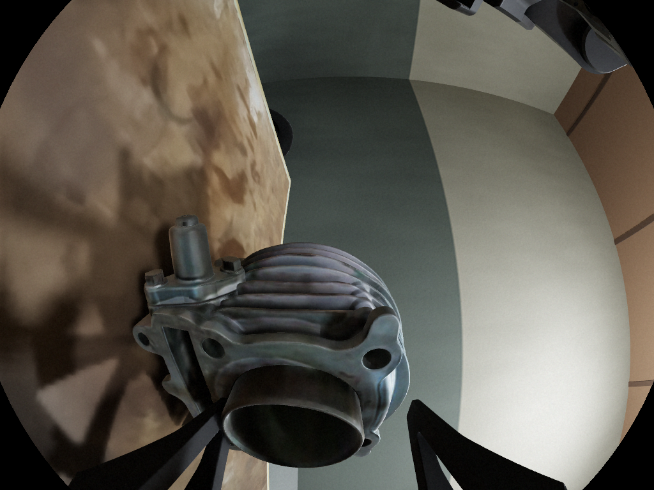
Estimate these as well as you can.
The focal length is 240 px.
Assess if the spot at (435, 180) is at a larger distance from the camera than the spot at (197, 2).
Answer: Yes.
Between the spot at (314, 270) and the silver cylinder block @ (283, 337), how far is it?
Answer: 4.0 centimeters.
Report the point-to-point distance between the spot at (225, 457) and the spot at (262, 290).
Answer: 8.1 centimeters.
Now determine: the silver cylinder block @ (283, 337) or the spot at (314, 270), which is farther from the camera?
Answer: The spot at (314, 270).
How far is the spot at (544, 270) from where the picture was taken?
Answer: 85.8 centimeters.
